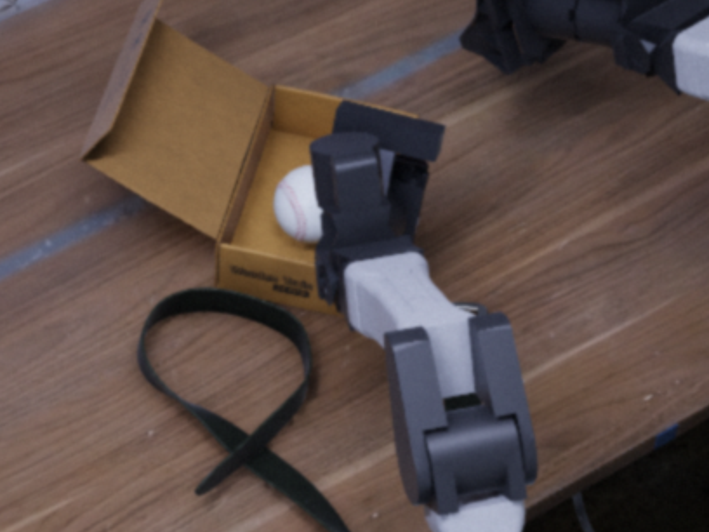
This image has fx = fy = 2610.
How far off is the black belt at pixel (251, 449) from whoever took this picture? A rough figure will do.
7 ft
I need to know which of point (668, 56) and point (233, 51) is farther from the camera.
point (233, 51)
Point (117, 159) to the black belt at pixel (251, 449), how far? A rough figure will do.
1 ft
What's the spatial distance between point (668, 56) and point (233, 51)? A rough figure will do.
2 ft
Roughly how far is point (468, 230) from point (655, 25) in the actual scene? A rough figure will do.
1 ft
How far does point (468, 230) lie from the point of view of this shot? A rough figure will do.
8 ft
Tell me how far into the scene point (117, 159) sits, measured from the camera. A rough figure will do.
7 ft
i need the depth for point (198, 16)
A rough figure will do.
8 ft
